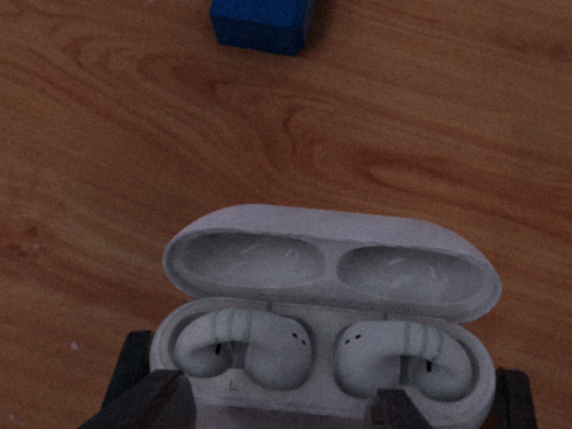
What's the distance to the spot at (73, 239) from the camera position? 0.422 m
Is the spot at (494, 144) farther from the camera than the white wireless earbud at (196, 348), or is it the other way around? The spot at (494, 144)
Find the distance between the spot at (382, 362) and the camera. 0.169 m
